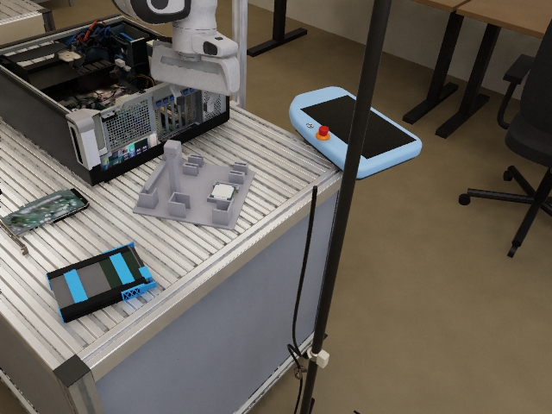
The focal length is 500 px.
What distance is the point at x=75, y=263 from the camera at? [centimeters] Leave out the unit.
91.1

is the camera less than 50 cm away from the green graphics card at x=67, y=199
no

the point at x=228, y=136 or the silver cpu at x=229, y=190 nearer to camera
silver cpu at x=229, y=190

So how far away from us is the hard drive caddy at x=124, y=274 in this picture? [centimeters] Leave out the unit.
89.7

